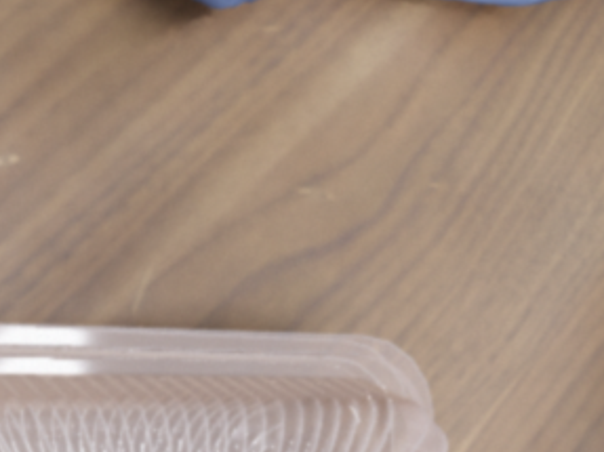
Seen from the camera, the spot at pixel (169, 278) lies at a depth of 26.4 centimetres.
Of the spot at pixel (299, 3) and the spot at pixel (112, 213), the camera is farther from the spot at pixel (299, 3).
In camera coordinates, the spot at pixel (472, 91) has a depth of 32.3 centimetres.
From the lens, the spot at pixel (325, 137) is about 29.5 centimetres away.
The camera depth at the spot at pixel (384, 333) is 28.9 centimetres.
The distance between the lens and the spot at pixel (72, 97) is 26.2 centimetres.
